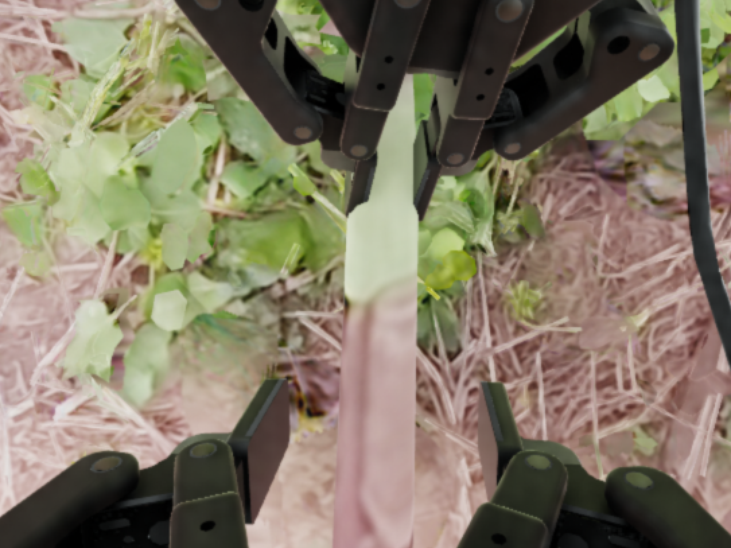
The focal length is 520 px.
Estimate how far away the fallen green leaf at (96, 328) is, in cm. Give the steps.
Real span ≈ 8.2 cm
Edges: (89, 380), (101, 296)
Span in pixels = sqrt((101 - 89)^2 + (380 - 296)^2) = 85 px
Depth = focal length * real span / span in pixels = 520 * 8.2 / 85 = 50.2 cm
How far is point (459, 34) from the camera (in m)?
0.138
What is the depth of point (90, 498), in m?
0.100
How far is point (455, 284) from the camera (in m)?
0.527
